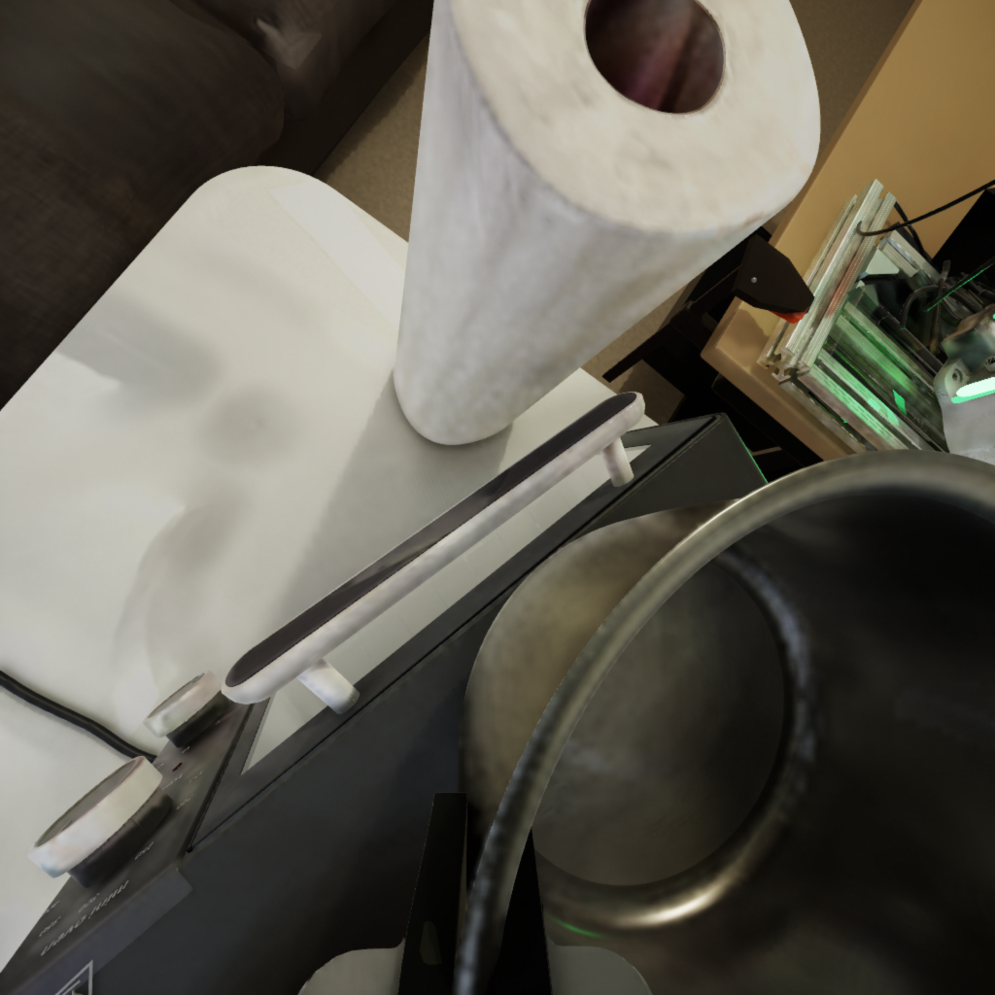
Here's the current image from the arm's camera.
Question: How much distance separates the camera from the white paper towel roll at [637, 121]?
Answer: about 4.3 inches

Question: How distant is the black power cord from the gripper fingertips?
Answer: about 14.3 inches

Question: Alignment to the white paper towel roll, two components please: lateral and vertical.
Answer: 1.6 inches right, 6.7 inches up

